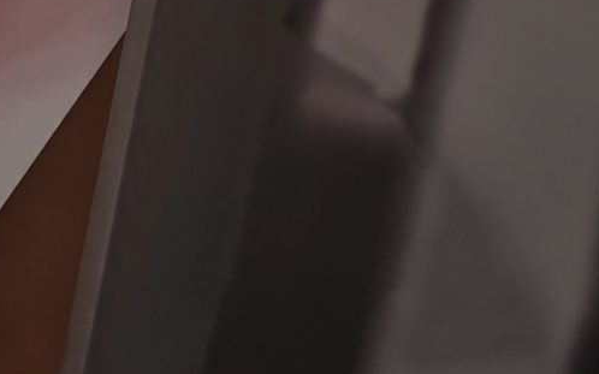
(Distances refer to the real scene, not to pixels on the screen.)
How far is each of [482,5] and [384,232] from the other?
0.02 m

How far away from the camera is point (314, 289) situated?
9.0 centimetres

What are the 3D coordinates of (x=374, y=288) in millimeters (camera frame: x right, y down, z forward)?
(7, 9, 92)

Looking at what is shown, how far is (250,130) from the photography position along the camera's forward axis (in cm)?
8.5

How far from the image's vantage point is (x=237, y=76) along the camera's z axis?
85 millimetres

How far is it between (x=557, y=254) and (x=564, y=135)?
1.2cm

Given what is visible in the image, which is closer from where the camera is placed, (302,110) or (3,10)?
(302,110)

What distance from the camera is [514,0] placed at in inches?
3.68

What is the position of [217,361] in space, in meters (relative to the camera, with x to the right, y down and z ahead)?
(-0.007, 0.015, 0.087)

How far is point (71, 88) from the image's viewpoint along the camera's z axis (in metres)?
0.11

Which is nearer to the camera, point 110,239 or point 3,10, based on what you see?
point 110,239

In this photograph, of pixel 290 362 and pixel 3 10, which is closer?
pixel 290 362

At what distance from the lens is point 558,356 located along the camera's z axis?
0.334ft

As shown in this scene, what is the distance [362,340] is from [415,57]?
0.03m

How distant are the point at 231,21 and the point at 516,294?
0.130ft

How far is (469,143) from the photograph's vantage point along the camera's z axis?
9.4cm

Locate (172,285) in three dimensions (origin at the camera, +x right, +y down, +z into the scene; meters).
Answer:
(-0.011, 0.009, 0.087)

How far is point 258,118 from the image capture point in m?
0.09

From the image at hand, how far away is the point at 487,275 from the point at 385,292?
0.01 m

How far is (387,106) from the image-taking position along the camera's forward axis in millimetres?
90

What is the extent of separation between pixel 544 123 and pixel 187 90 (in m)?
0.04
